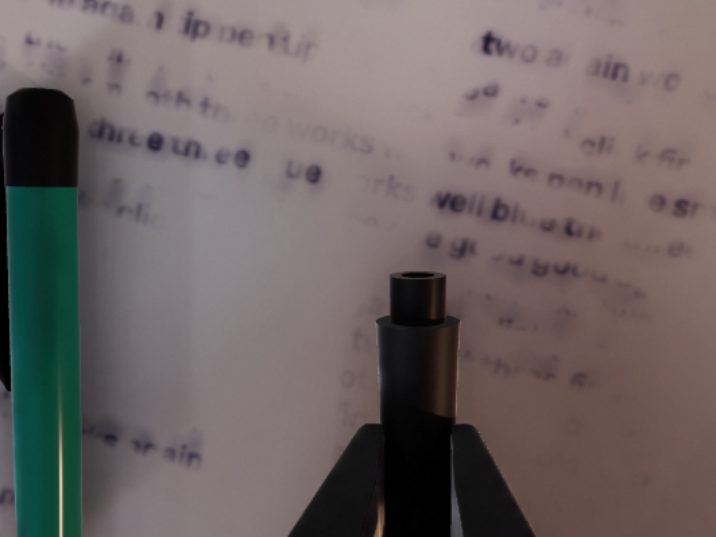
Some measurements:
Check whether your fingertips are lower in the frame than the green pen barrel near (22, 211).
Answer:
Yes.
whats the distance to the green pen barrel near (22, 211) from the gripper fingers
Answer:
My estimate: 7.8cm.
